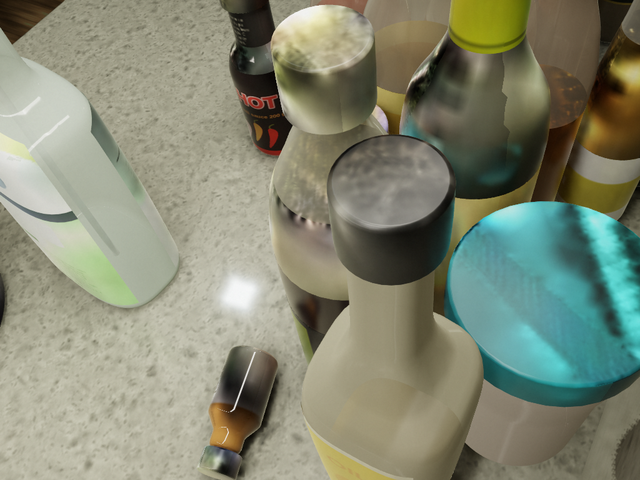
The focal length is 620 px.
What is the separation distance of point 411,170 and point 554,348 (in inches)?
5.31

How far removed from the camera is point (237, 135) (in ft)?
1.676

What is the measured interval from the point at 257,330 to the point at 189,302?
5.5cm

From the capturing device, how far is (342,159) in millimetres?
135

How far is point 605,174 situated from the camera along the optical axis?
373 mm

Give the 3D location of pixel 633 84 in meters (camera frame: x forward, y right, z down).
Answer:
(0.323, 0.164, -0.082)

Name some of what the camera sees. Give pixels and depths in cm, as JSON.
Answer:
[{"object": "small bottle", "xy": [244, 382], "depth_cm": 35.4}, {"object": "spray bottle", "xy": [40, 160], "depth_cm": 30.7}]

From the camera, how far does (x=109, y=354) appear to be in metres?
0.410

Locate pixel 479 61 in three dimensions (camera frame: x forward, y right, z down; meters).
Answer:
(0.239, 0.062, -0.069)

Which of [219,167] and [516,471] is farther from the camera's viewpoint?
[219,167]

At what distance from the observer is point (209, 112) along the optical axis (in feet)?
1.738

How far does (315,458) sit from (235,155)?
24.9cm

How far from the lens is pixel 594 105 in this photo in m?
0.348

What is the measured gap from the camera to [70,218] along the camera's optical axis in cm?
33.8

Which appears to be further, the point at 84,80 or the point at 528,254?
the point at 84,80

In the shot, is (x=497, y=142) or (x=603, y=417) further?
(x=603, y=417)

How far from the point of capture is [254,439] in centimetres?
36.7

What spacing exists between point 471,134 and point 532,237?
51 mm
